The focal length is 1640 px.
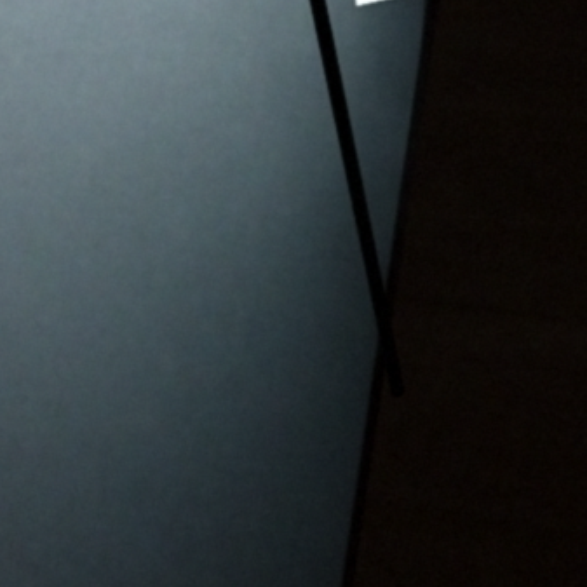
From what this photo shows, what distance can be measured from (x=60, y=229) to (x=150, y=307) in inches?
2.54

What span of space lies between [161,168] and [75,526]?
0.178m

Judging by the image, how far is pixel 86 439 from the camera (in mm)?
780

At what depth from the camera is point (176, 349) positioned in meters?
0.781

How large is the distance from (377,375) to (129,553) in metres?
0.140

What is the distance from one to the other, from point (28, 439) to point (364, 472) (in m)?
0.162

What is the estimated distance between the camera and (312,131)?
0.793 m

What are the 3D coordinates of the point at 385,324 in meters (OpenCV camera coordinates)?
(0.035, 0.012, 0.628)

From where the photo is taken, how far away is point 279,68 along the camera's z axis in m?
0.806

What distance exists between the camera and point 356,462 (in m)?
0.747

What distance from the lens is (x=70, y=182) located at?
2.678 feet

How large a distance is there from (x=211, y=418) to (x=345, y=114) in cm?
24.0

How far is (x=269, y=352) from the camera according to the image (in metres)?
0.770

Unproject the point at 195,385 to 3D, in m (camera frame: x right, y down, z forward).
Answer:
(-0.046, 0.043, 0.774)

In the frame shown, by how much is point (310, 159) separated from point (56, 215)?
131 millimetres

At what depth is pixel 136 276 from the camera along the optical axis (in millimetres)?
795

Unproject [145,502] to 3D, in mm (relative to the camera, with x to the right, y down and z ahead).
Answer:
(-68, 97, 765)

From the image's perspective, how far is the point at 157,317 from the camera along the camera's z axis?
0.787 m
